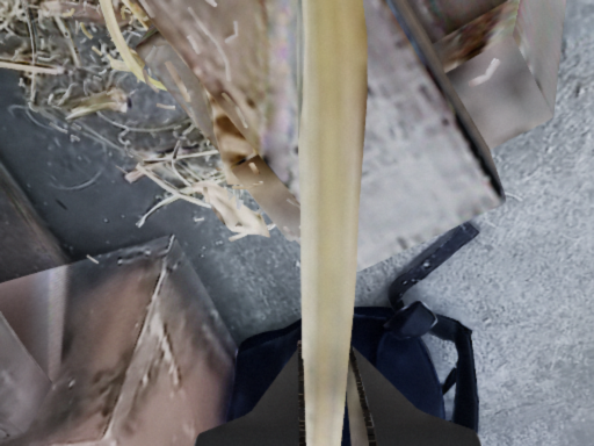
What depth would a depth sensor at the camera report for the point at <253, 337>?
1. 223.0 centimetres 2. 88.7 centimetres 3. 140.6 centimetres
2.
Give the 3D distance separating the point at <253, 337> and the point at <335, 317>.
1. 134.0 centimetres 2. 80.8 centimetres
2.
Of the two, the point at <282, 172> and the point at <267, 427>, which one is farther back?
1. the point at <267, 427> 2. the point at <282, 172>
2.
